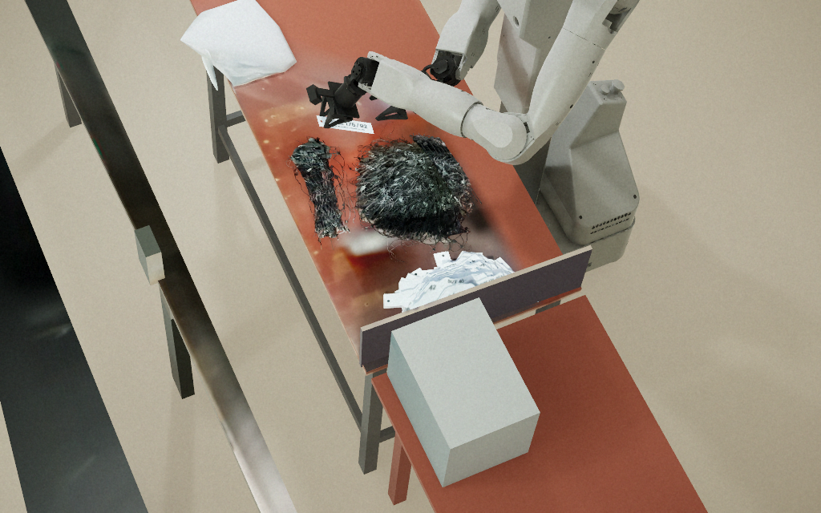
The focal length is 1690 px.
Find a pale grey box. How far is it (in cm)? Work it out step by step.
Position in the image: (486, 403)
Opposite edges: (426, 318), (498, 464)
Span in pixels = √((498 - 426)² + (464 - 318)²) = 163 px
Actual span ≈ 39.9 cm
Distance from the camera = focal length × actual span / span in pixels = 1690 × 39.9 / 163 = 413.7 cm
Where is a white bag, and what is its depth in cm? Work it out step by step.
Position in the image: (241, 57)
Opposite edges: (203, 62), (277, 24)
Span in pixels = √((277 - 203)² + (62 - 24)²) = 83 px
Actual span ≈ 24.1 cm
Distance from the camera = focal length × actual span / span in pixels = 1690 × 24.1 / 83 = 490.7 cm
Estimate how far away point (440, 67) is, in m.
4.292
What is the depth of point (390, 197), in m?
4.401
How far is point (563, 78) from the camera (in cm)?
388.0
